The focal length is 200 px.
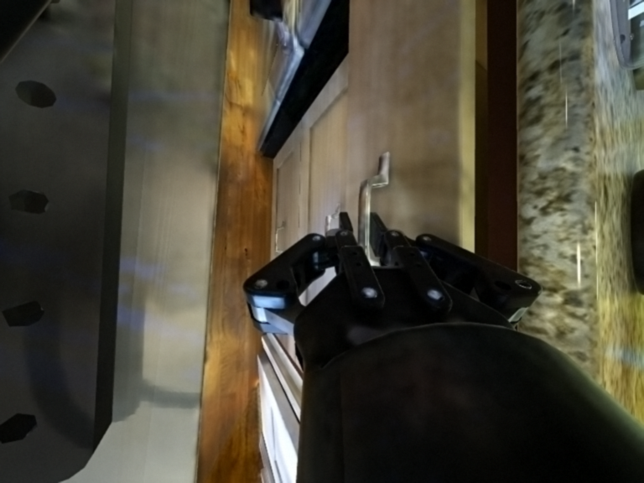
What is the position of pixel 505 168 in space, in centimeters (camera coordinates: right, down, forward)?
(16.0, -6.3, 17.2)

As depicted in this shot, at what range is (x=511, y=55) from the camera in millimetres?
170

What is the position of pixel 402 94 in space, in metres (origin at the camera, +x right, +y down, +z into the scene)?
(0.069, -0.125, 0.167)

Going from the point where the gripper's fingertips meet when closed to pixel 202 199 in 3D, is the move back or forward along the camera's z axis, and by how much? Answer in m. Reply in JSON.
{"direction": "back", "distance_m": 0.096}

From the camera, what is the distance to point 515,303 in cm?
8.4

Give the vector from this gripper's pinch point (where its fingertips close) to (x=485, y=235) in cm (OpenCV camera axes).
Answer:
(24.9, 0.6, 16.5)

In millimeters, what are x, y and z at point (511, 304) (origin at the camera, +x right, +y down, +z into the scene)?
(81, 27, 84)

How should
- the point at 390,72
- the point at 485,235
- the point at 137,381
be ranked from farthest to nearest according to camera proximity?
the point at 485,235 > the point at 390,72 > the point at 137,381

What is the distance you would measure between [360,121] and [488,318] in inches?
8.46

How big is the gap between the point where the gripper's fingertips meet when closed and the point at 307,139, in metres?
0.426

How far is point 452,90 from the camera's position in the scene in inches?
5.17

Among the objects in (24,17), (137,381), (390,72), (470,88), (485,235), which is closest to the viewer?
(24,17)

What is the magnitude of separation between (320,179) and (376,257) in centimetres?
31.6

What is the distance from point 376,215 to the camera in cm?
15.9

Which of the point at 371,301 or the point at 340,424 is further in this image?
the point at 371,301

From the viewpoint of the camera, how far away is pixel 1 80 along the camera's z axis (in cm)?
4.4

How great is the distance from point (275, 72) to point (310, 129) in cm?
22.3

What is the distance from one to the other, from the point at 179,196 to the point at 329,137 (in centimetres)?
41.8

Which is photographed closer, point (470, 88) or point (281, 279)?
point (281, 279)

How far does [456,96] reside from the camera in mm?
129

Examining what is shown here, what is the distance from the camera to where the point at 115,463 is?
0.207 ft

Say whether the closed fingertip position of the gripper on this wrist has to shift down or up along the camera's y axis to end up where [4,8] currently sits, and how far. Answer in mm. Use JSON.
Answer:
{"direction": "up", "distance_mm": 17}

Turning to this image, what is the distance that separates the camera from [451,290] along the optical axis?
86 millimetres

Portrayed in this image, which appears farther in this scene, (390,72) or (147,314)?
(390,72)

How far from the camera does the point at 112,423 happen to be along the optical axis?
0.063 meters

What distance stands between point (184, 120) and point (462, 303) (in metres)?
0.130

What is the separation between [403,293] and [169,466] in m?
0.107
